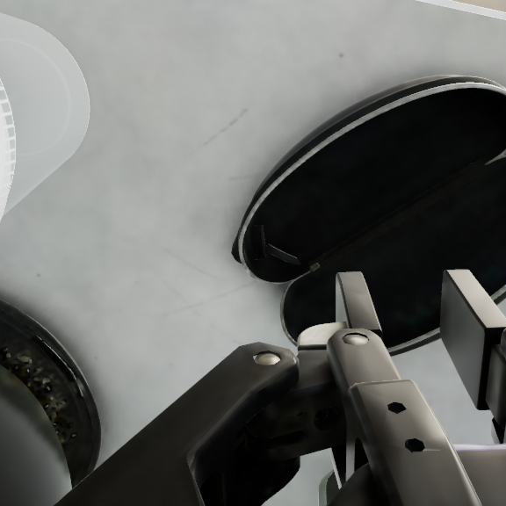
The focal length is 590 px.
1. left or right for the spot at pixel x=118, y=430
left
2. To point the jaws dead-on at the spot at pixel x=52, y=329, how much should they move horizontally and vertically in the gripper's frame? Use mm.
left: 179, down: 102
3. Would the hand remain short of the spot at pixel x=52, y=329 following a 240 millimetres forward move along its axis?
no
4. What's the range from the camera to the spot at pixel x=118, y=430? Use mm.
390
